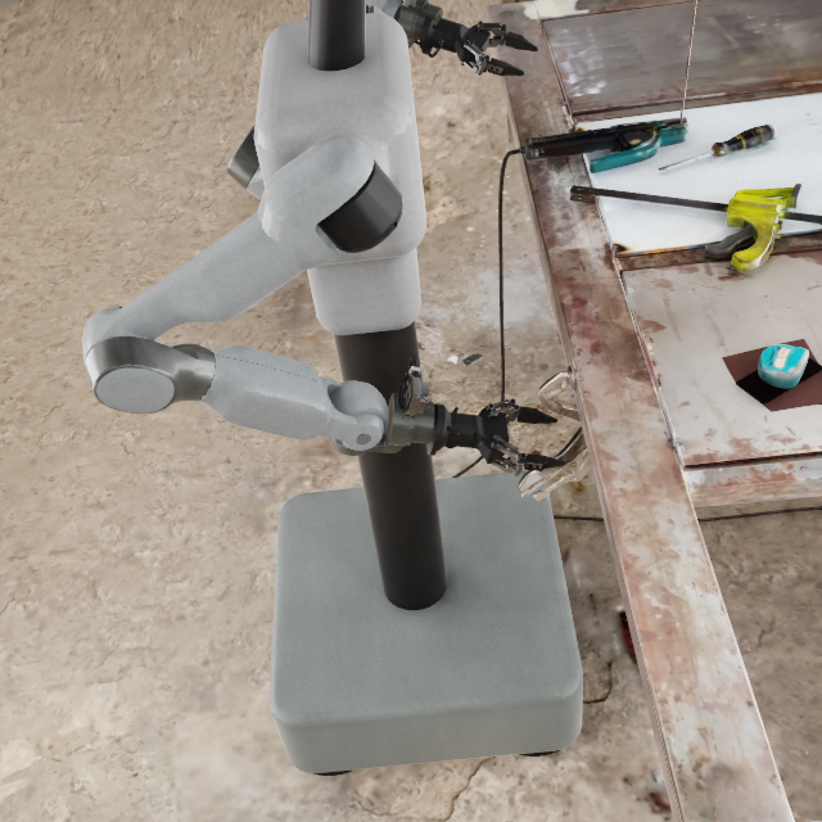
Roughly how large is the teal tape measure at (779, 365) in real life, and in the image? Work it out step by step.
Actual size ≈ 5.7 cm
Edges: (759, 361), (804, 370)
Size in pixels = √((804 - 759)² + (370 - 361)²) = 46 px
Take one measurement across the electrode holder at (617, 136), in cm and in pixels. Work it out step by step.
Actual size ≈ 28.1 cm
Edges: (527, 160), (688, 136)
Size in pixels = √((688 - 527)² + (160 - 136)²) = 163 px
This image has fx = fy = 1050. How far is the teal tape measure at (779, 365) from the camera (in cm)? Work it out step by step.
Distance = focal length × actual size / size in pixels = 1050 × 5.7 / 46 = 130.1 cm
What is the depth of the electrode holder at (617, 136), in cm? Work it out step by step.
Distance = focal length × actual size / size in pixels = 1050 × 28.1 / 163 = 181.0 cm
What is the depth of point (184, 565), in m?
2.537
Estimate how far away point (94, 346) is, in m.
1.274
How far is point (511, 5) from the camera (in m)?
2.326
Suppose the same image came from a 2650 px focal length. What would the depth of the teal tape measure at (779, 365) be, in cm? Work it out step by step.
Distance = focal length × actual size / size in pixels = 2650 × 5.7 / 46 = 328.4 cm
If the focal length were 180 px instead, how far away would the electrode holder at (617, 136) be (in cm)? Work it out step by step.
Distance = focal length × actual size / size in pixels = 180 × 28.1 / 163 = 31.0 cm
